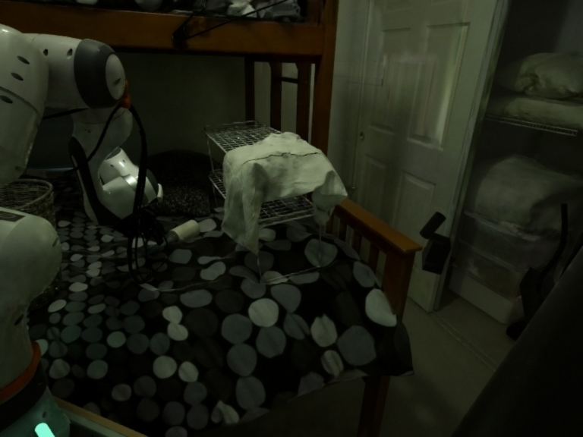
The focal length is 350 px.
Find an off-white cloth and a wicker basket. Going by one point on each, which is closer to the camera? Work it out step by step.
Off-white cloth: pixel (281, 178), depth ≈ 97.1 cm
Wicker basket: pixel (46, 204), depth ≈ 83.9 cm
Compare the depths: 83.9 < 97.1
Answer: wicker basket
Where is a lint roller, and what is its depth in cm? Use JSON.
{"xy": [182, 234], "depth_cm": 125.3}
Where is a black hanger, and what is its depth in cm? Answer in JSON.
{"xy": [178, 35], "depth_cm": 104.9}
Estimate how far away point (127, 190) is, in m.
0.871
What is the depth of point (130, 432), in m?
0.600
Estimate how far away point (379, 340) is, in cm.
104.3
